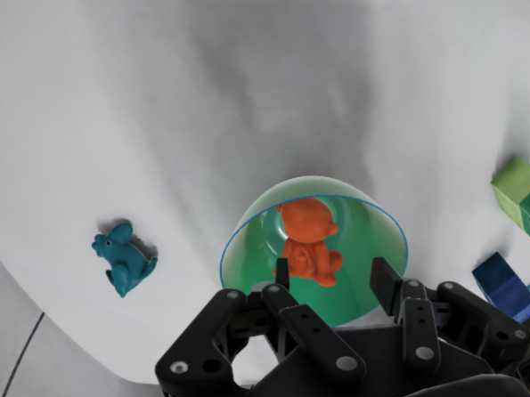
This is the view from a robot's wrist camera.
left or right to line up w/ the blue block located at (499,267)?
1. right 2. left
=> 1. right
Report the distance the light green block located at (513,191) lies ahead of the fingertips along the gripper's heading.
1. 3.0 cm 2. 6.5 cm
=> 2. 6.5 cm
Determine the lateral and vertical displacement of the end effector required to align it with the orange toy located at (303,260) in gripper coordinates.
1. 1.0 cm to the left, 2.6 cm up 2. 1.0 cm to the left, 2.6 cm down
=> 2. 1.0 cm to the left, 2.6 cm down
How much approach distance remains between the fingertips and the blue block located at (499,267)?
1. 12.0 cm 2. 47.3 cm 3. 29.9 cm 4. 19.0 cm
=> 1. 12.0 cm
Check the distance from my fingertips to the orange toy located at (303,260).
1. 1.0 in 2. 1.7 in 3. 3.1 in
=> 3. 3.1 in
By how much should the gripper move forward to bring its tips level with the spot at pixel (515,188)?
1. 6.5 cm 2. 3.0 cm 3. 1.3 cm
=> 1. 6.5 cm
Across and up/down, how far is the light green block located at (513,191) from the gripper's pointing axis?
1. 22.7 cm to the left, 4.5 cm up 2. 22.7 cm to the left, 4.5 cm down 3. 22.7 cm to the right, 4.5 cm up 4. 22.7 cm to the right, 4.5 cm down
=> 3. 22.7 cm to the right, 4.5 cm up
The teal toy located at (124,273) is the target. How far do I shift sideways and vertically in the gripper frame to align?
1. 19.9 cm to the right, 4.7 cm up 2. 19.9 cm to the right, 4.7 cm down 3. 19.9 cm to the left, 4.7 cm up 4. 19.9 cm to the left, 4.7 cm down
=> 4. 19.9 cm to the left, 4.7 cm down
